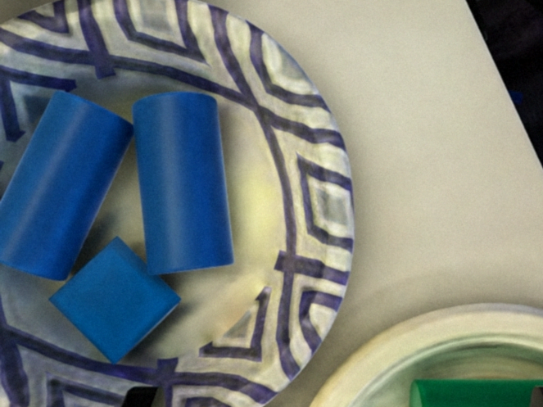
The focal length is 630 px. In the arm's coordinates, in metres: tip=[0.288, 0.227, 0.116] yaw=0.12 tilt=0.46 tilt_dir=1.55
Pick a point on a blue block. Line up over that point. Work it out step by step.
Blue block: pixel (182, 153)
Where the gripper would land: (313, 339)
Error right in the picture: about -0.047 m
Error up in the picture: about 0.065 m
Picture right, in the arm's axes = (cos(yaw), sin(yaw)) = (cos(0.12), sin(0.12)) = (0.993, 0.120)
Picture up, in the arm's axes = (-sin(yaw), cos(yaw)) = (-0.120, 0.993)
Move = error right * picture right + error up * picture up = -0.047 * (0.993, 0.120) + 0.065 * (-0.120, 0.993) = (-0.054, 0.059) m
Target = tip + move = (0.288, 0.227) + (-0.054, 0.059) = (0.234, 0.286) m
Length of the move = sqrt((-0.054)^2 + 0.059^2) = 0.080 m
Already lined up (within 0.02 m)? 0.080 >= 0.02, so no
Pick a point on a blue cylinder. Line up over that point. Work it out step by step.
Blue cylinder: pixel (67, 185)
Where the gripper would land: (313, 339)
Error right in the picture: about -0.084 m
Error up in the picture: about 0.054 m
Picture right, in the arm's axes = (cos(yaw), sin(yaw)) = (cos(0.12), sin(0.12)) = (0.993, 0.120)
Picture up, in the arm's axes = (-sin(yaw), cos(yaw)) = (-0.120, 0.993)
Move = error right * picture right + error up * picture up = -0.084 * (0.993, 0.120) + 0.054 * (-0.120, 0.993) = (-0.090, 0.044) m
Target = tip + move = (0.288, 0.227) + (-0.090, 0.044) = (0.198, 0.271) m
Length of the move = sqrt((-0.090)^2 + 0.044^2) = 0.100 m
Already lined up (within 0.02 m)? 0.100 >= 0.02, so no
